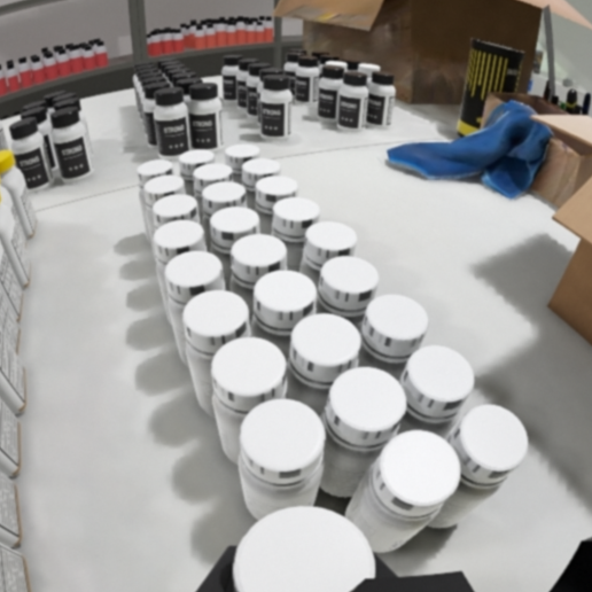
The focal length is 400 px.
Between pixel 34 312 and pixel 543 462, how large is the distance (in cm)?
41.2

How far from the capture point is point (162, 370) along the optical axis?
26.8 centimetres

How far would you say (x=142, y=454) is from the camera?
21.9 centimetres

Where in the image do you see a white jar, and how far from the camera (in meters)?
(286,441), 0.151 meters

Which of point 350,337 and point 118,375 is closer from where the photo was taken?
point 350,337

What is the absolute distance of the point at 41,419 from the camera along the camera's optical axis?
0.23 meters

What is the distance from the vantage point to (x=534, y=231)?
1.418 feet

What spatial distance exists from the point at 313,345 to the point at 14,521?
19.7cm

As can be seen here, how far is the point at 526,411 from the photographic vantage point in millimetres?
249

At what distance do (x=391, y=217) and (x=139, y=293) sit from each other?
10.90 inches

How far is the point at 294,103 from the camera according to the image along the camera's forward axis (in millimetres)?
771

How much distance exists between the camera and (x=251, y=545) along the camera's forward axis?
0.09m

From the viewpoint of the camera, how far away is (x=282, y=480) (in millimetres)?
147

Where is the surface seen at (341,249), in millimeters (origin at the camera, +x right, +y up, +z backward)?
(28, 29, -249)

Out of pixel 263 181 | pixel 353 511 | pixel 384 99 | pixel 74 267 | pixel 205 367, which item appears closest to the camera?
pixel 353 511

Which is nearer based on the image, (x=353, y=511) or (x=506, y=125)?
(x=353, y=511)

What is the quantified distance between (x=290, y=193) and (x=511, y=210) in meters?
0.33

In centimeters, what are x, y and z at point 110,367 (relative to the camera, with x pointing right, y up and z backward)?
(-13.3, -5.3, -26.5)
